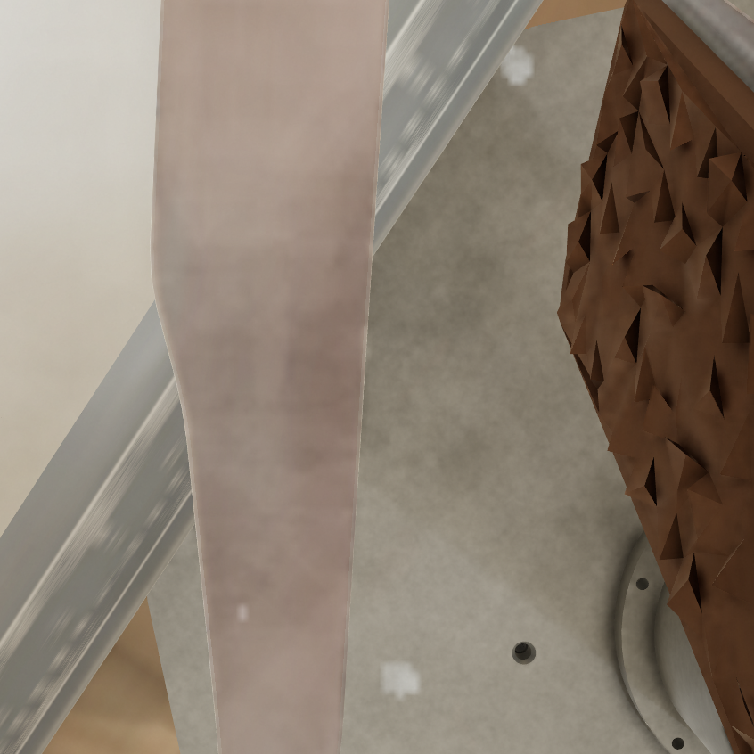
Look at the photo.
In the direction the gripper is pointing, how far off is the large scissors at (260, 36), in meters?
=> The gripper's remaining advance to be level with the large scissors at (260, 36) is 0.028 m.
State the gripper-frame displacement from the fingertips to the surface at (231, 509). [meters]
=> The displacement from the fingertips to the surface at (231, 509) in the end-effector frame is 0.000 m right, 0.042 m down and 0.009 m forward.
